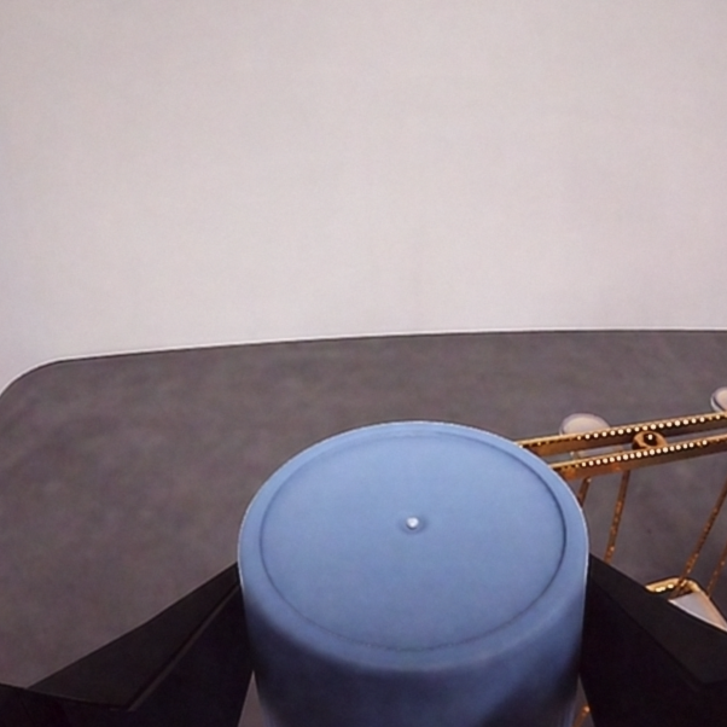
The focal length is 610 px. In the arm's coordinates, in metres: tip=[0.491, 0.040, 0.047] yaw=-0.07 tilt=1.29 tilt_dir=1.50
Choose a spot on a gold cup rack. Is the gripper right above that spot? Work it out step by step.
Gold cup rack: at (589, 442)
Where the gripper would land: (415, 669)
Gap right in the image ≈ 0.056 m
Gap up in the image ≈ 0.058 m
Image right, in the arm's axes = (cos(yaw), sin(yaw)) = (cos(-0.07), sin(-0.07)) = (0.998, -0.070)
Image up, in the arm's axes = (-sin(yaw), cos(yaw)) = (0.070, 0.998)
Move = gap right * image right + gap up * image up = 0.056 * (0.998, -0.070) + 0.058 * (0.070, 0.998) = (0.060, 0.054) m
Goal = tip + move = (0.491, 0.040) + (0.060, 0.054) = (0.551, 0.094) m
Length of the move = sqrt(0.060^2 + 0.054^2) = 0.081 m
Lined up (within 0.02 m)? 0.081 >= 0.02, so no
